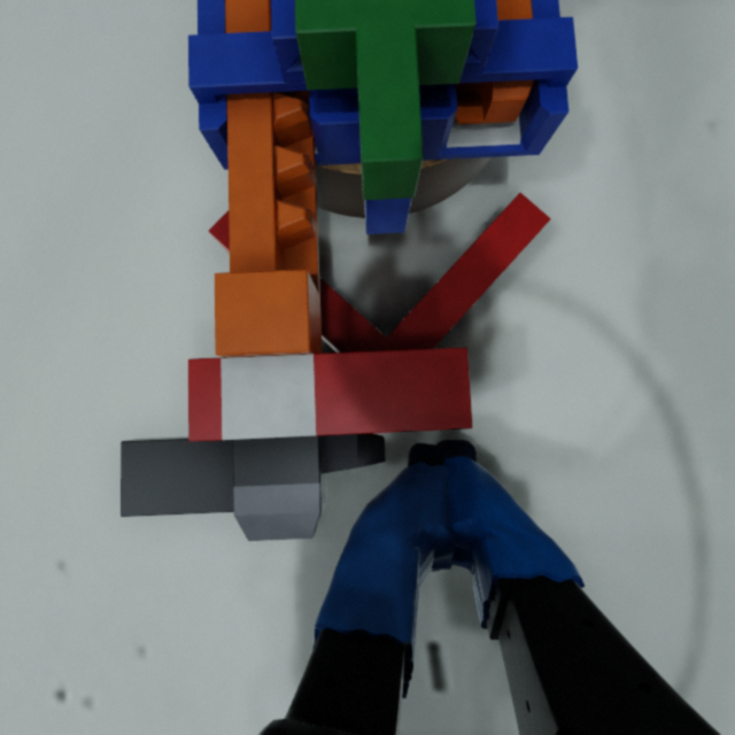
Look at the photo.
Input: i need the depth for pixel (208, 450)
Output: 8.8cm
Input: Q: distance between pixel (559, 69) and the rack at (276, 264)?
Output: 7.2cm
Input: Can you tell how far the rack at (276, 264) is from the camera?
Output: 8.8cm
